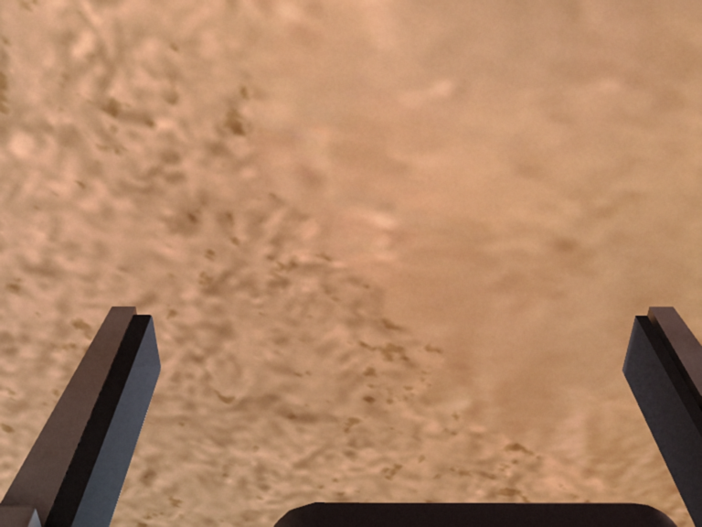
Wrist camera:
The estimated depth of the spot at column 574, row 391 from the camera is 54.7 cm.
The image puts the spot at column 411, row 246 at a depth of 48.5 cm.
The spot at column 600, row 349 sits 52.8 cm from the camera.
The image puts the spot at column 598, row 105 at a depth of 43.7 cm.
